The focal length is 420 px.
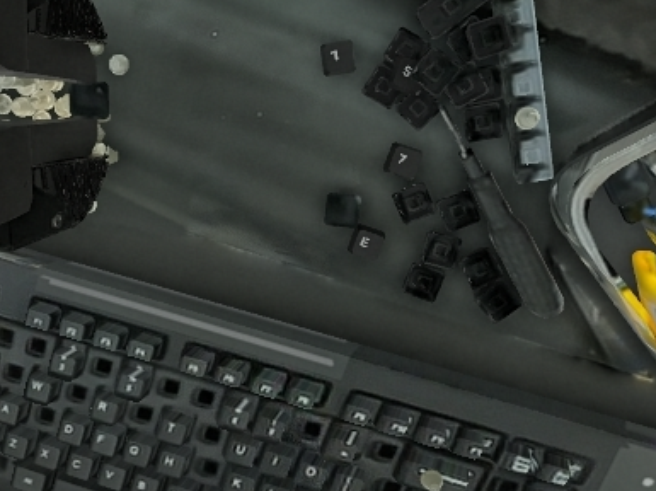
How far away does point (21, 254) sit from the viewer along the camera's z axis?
0.211 m

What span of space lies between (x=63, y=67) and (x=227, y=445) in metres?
0.207

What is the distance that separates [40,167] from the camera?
0.384ft

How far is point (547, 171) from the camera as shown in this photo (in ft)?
0.749

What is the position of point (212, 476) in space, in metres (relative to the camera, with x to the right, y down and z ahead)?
(-0.071, 0.119, 0.256)

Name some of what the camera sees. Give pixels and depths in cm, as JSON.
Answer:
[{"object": "upturned space bar", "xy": [515, 67], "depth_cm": 21.2}, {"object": "loose keycap", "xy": [440, 75], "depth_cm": 19.4}, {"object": "long screwdriver", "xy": [512, 239], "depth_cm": 22.5}, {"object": "black keyboard", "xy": [150, 381], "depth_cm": 23.4}]

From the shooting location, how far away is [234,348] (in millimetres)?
232

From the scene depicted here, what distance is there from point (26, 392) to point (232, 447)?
115 mm

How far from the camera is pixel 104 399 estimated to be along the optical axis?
0.755 ft

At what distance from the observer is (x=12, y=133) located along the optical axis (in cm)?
10.1

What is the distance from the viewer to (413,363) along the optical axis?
25.6 centimetres

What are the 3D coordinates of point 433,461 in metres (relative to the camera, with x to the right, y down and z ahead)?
(0.045, 0.102, 0.259)

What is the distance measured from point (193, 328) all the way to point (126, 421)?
0.068 meters

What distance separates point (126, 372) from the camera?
227mm
